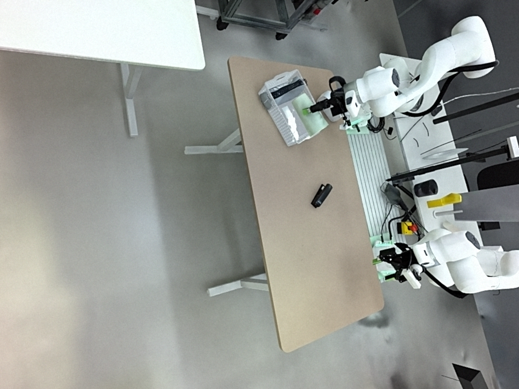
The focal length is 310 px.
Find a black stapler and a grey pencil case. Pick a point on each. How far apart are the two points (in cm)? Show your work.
Black stapler: pixel (321, 191), depth ~ 135.3 cm
Grey pencil case: pixel (294, 88), depth ~ 130.2 cm
Gap across the image ~ 45.2 cm
Depth gap = 135.3 - 130.2 = 5.1 cm
Distance = sqrt(gap across the image**2 + depth gap**2) = sqrt(45.2**2 + 5.1**2) = 45.5 cm
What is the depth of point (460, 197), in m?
1.72
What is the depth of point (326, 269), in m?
1.32
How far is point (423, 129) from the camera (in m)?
2.01
